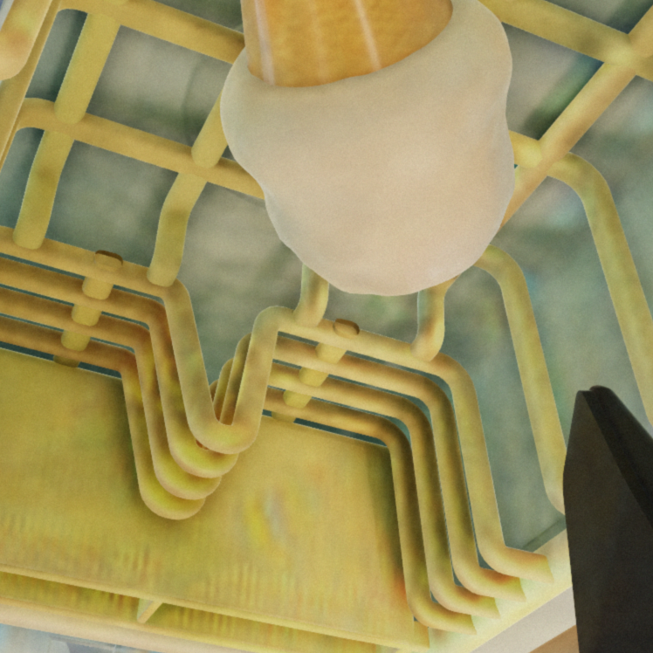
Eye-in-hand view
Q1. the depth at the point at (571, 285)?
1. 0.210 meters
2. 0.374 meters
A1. 1

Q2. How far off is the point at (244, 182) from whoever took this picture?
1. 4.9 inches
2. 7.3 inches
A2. 2

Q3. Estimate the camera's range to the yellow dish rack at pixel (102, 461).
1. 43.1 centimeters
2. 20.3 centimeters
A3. 2

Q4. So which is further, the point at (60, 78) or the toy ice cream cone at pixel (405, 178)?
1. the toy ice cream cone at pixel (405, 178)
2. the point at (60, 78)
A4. 2

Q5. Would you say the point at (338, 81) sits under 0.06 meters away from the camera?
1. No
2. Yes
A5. 1

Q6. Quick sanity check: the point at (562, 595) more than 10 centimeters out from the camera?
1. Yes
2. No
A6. 1

